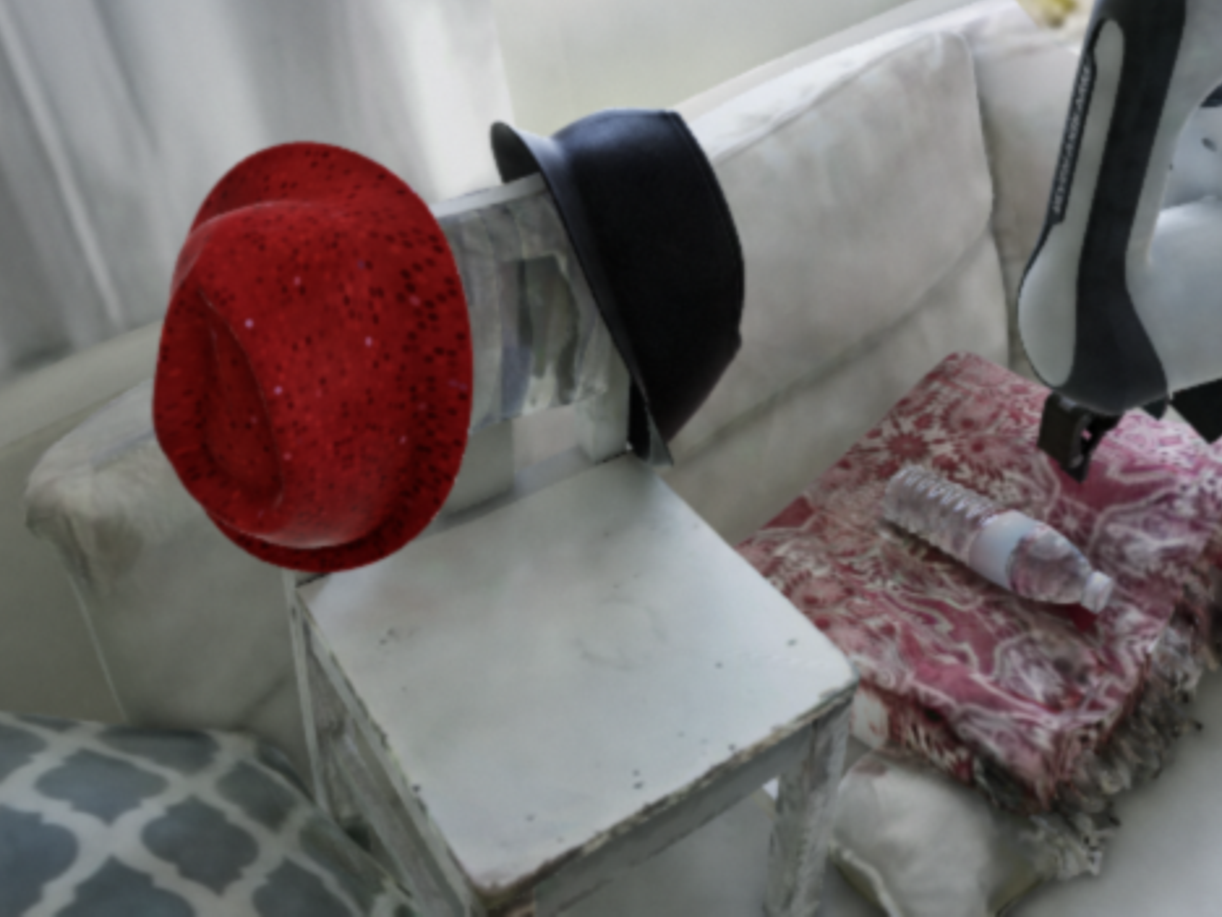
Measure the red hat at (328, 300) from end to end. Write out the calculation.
Actual size: about 26.8 cm
Opposite edges: (284, 566), (353, 151)
Apparent size = sqrt((353 - 284)^2 + (566 - 151)^2) = 421 px
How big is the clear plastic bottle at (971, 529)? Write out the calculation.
Actual size: about 17.4 cm
Opposite edges: (887, 487), (1083, 585)
Apparent size = sqrt((1083 - 887)^2 + (585 - 487)^2) = 219 px
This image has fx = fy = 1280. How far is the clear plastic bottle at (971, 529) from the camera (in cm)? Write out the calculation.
Depth = focal length * actual size / apparent size = 1280 * 17.4 / 219 = 101.7 cm
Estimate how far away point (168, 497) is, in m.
0.897
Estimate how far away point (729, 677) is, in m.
0.784
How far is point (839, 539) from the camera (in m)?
1.100
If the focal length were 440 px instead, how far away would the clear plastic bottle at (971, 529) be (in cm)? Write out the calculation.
Depth = focal length * actual size / apparent size = 440 * 17.4 / 219 = 35.0 cm
